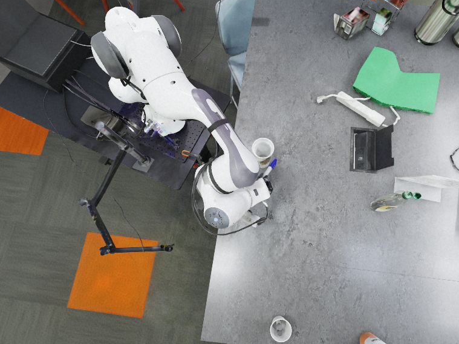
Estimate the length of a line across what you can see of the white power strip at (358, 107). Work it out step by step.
Actual size ≈ 19.7 cm
Endpoints: (346, 100), (382, 122)
Size in pixels = √((382 - 346)² + (122 - 100)²) = 42 px
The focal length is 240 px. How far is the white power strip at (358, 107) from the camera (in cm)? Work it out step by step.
Distance from the camera = focal length · actual size / size in pixels = 240 · 19.7 / 42 = 112.6 cm
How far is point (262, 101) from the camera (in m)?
1.179
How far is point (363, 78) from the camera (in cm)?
116.3
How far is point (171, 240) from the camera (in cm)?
200.1
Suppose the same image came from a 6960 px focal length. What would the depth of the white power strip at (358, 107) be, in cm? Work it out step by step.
Distance from the camera = focal length · actual size / size in pixels = 6960 · 19.7 / 42 = 3264.6 cm
